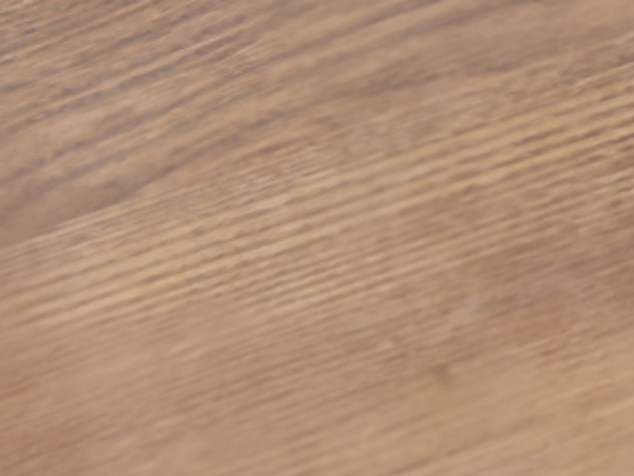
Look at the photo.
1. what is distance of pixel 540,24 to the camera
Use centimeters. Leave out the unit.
25.4
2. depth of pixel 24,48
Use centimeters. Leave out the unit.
26.4
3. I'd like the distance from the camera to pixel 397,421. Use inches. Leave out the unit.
8.8
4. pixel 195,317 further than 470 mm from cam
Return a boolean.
False
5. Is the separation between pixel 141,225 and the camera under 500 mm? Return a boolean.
True
